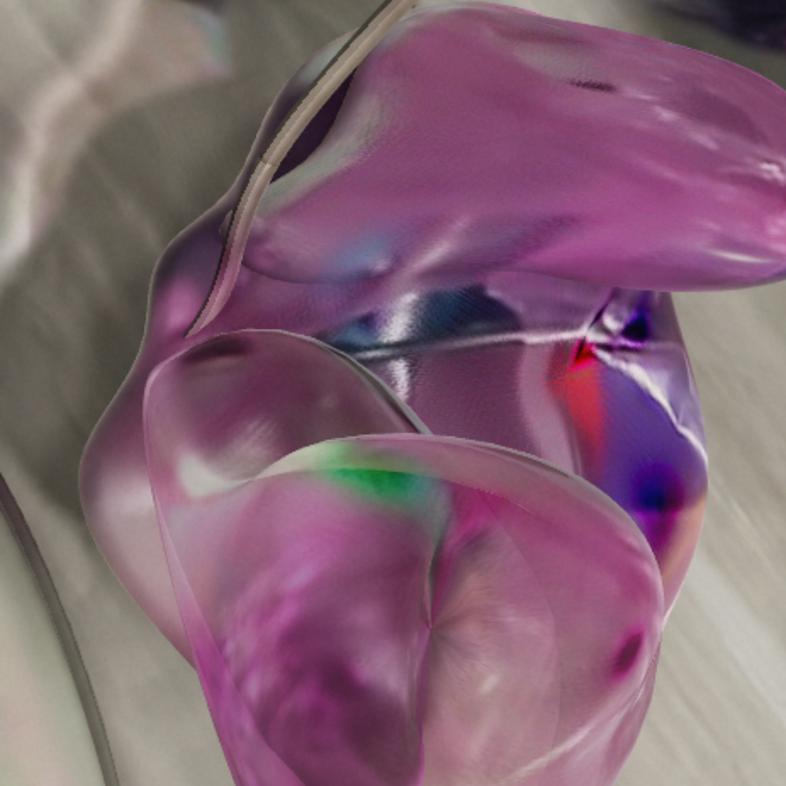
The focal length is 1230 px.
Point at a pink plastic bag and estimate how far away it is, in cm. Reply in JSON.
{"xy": [484, 335], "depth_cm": 33.5}
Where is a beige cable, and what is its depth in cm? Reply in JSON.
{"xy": [236, 238], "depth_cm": 34.5}
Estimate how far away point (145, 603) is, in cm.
33.3
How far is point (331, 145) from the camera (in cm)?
35.3
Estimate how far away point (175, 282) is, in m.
0.366
